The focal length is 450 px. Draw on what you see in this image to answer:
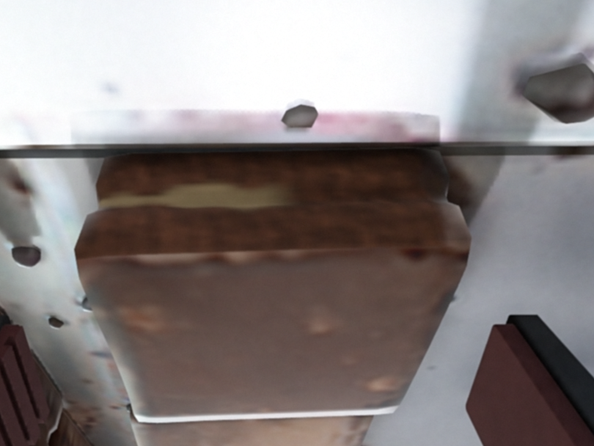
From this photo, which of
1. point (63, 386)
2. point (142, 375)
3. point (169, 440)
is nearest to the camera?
point (142, 375)

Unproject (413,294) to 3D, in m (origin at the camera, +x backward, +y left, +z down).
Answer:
(-0.071, -0.017, 0.011)

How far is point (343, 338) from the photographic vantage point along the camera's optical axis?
78mm

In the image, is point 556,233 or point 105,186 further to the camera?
point 556,233

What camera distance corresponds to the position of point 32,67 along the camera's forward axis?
0.186 feet

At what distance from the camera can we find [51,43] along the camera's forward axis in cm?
5.5

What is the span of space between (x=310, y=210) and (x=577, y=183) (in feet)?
0.177

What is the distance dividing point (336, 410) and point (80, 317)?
0.212ft

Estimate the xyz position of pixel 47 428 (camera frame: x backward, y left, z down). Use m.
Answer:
(-0.130, 0.074, 0.061)

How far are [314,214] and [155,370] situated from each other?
0.141ft

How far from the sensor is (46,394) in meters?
0.127

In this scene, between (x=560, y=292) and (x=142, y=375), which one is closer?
(x=142, y=375)

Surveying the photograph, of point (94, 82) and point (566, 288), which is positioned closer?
point (94, 82)

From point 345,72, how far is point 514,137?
0.030 m

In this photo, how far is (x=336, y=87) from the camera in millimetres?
64

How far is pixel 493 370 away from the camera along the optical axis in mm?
79

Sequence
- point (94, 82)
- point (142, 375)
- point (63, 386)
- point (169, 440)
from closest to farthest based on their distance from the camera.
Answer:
point (94, 82) → point (142, 375) → point (169, 440) → point (63, 386)

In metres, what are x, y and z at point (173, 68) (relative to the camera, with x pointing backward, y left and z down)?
(-0.059, 0.017, -0.021)

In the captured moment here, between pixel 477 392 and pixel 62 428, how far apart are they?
0.423ft

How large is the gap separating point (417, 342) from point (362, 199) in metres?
0.029

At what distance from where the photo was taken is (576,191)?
9.0cm

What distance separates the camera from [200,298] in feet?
0.218

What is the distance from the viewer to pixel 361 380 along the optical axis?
0.296 feet
